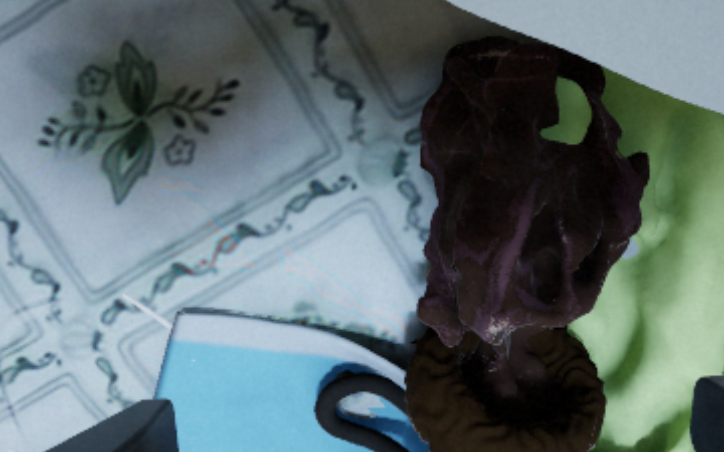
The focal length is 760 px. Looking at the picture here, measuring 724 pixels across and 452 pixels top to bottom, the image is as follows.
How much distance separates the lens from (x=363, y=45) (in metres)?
0.202

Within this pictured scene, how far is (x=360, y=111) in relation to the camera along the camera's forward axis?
0.206 m

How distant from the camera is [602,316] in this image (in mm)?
214

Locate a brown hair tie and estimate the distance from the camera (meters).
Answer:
(453, 428), 0.186 meters

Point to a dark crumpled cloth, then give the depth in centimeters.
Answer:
(501, 282), 16.1 centimeters

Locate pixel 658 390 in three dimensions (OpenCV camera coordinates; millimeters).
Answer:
(80, 44, 204)

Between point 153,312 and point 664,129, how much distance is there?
0.148 m

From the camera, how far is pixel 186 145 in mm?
208

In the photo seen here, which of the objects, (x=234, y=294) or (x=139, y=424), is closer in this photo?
(x=139, y=424)

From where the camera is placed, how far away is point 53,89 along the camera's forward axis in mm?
206

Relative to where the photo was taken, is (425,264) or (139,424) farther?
(425,264)

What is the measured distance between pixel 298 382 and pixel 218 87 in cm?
8.6

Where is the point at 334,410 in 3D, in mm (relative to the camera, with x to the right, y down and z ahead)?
(-8, 53, 215)

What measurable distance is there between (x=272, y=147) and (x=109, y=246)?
0.054 meters

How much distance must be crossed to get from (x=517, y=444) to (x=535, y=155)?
7.0 cm

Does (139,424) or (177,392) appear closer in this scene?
(139,424)

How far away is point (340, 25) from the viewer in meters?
0.201

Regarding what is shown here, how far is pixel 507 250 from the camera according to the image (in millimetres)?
157

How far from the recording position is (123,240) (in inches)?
8.40
